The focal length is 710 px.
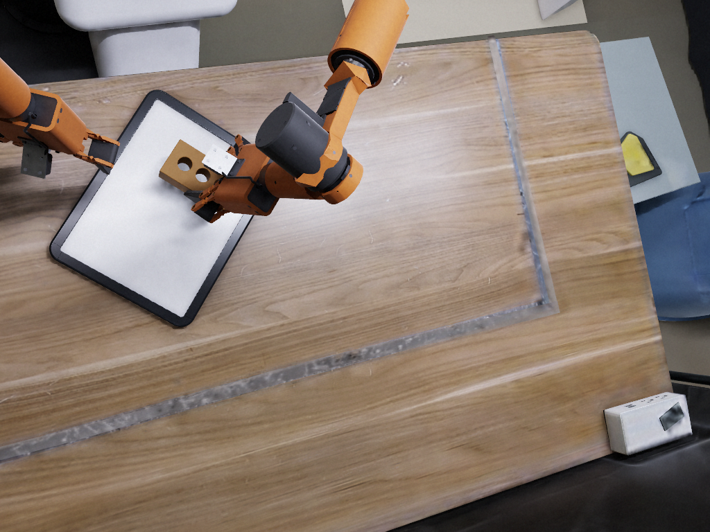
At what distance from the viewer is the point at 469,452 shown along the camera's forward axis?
112.3 cm

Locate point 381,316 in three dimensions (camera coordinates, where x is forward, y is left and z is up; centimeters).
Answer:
(109.5, -4.1, -7.8)

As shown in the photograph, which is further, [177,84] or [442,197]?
[442,197]

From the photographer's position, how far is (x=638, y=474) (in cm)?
109.1

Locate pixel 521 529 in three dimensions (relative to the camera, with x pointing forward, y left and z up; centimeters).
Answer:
(100.1, -23.6, -37.4)

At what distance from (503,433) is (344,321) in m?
0.325

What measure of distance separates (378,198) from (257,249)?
0.686 feet

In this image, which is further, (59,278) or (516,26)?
(516,26)

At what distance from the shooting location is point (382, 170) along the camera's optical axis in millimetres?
1116

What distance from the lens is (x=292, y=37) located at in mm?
2007

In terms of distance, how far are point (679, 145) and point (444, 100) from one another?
3.743 feet

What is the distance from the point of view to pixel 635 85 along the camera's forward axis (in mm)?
1965

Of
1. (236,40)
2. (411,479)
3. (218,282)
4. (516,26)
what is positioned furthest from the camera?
(516,26)

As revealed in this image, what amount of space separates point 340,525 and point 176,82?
694 mm

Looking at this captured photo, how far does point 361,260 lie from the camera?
1.093m

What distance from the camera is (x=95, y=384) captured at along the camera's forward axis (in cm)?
95.6

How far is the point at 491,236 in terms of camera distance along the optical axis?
1.169 meters
